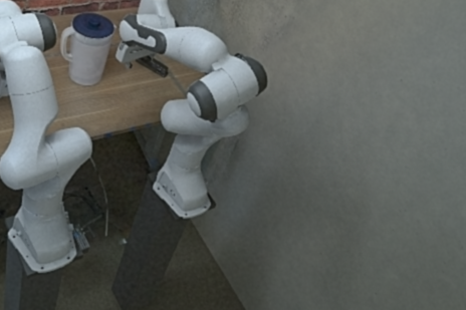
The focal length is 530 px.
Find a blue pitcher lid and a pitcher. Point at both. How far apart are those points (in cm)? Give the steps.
Blue pitcher lid: at (97, 25), depth ≈ 199.5 cm
Pitcher: at (80, 58), depth ≈ 203.0 cm
Offset in the image plane ≈ 14.3 cm
Depth offset = 203.0 − 199.5 = 3.5 cm
Straight-line distance = √(offset in the image plane² + depth offset²) = √(14.3² + 3.5²) = 14.7 cm
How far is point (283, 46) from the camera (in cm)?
202.8
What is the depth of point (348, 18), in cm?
174.7
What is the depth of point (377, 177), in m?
1.762
